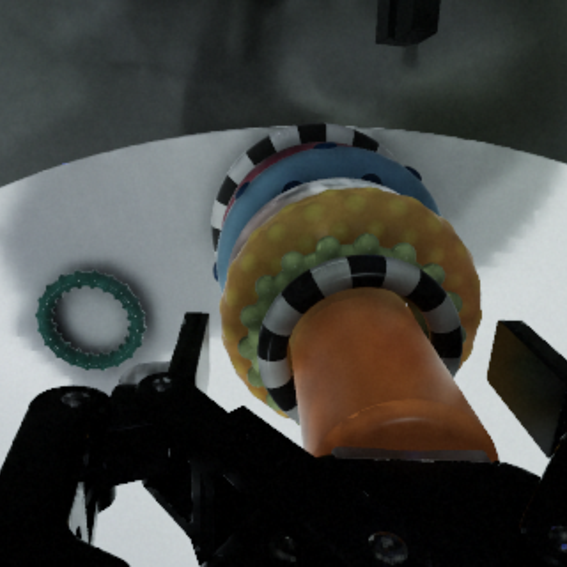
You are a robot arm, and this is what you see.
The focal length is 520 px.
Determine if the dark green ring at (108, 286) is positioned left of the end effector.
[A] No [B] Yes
B
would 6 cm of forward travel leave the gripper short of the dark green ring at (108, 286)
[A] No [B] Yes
B
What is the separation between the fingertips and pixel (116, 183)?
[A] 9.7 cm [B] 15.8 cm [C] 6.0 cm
B
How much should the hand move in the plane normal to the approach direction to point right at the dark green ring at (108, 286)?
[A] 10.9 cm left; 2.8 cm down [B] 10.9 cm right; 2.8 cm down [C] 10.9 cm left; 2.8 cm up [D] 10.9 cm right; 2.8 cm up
A
